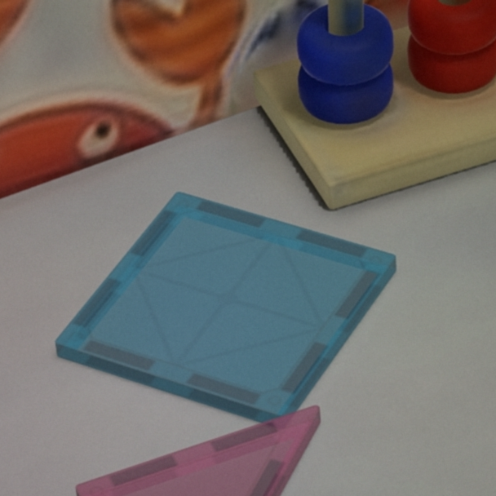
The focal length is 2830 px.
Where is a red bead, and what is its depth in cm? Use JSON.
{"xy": [427, 30], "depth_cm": 87.2}
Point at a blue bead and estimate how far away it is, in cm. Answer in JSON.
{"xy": [343, 67], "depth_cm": 86.2}
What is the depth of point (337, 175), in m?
0.863
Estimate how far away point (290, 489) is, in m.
0.780
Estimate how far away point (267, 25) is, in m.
0.898
